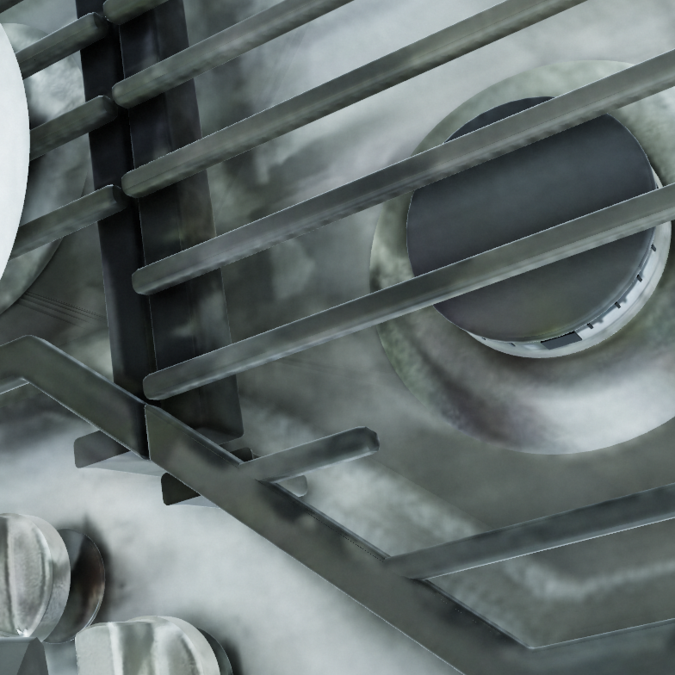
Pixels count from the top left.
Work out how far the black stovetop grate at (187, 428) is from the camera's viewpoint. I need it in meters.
roughly 0.31 meters
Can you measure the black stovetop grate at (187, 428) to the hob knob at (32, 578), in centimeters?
roughly 8 centimeters
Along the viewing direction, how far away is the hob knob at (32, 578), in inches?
roughly 13 inches
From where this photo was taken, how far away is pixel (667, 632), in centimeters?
roughly 23 centimeters
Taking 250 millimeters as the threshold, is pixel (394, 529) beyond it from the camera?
yes
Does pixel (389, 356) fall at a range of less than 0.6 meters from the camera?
yes
